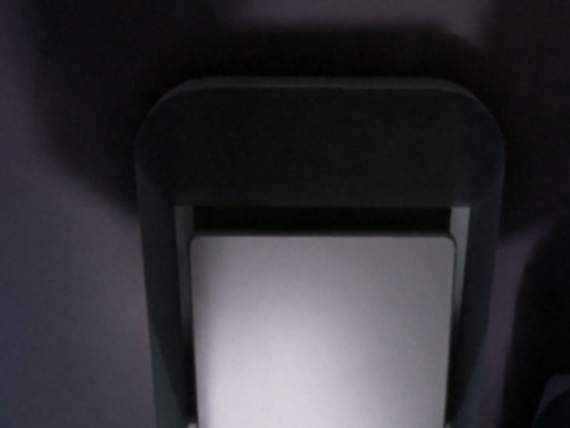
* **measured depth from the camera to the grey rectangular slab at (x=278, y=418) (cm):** 8.9
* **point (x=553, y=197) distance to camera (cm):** 11.2
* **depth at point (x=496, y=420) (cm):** 12.6
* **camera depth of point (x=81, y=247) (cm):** 11.7
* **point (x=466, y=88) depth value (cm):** 10.6
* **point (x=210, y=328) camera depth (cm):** 8.5
